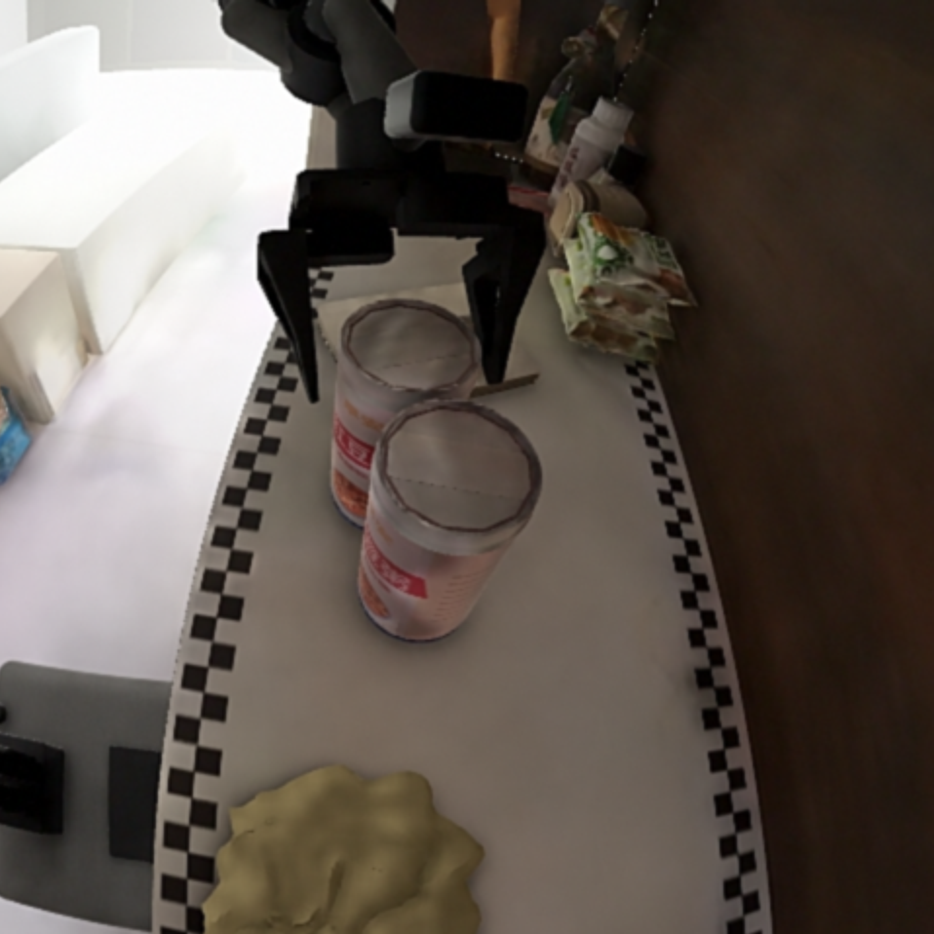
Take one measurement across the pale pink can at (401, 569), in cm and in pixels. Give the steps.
Physical size ≈ 5.6 cm
Edge pixels: (361, 555), (477, 596)
Size in the image = sqrt((477 - 361)^2 + (596 - 555)^2) = 123 px
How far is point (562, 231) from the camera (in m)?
0.52
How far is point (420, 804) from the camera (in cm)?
21.9
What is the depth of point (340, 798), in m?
0.21
